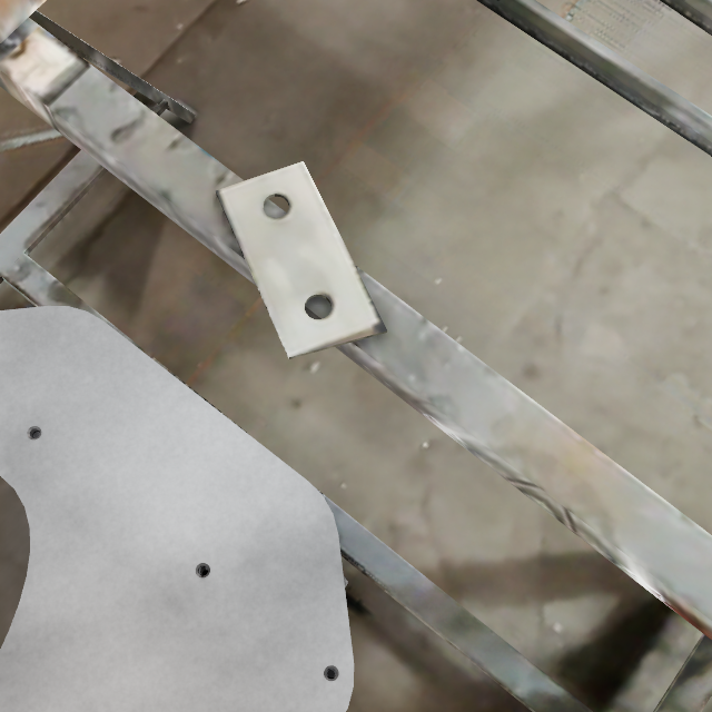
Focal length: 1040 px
Question: is the off-white metal plate at (302, 236) over 2.1 centimetres wide
Write 1 for yes and 0 for no.
Answer: 1

Question: What's the depth of the off-white metal plate at (302, 236) in this frame?
Answer: 53.2 centimetres

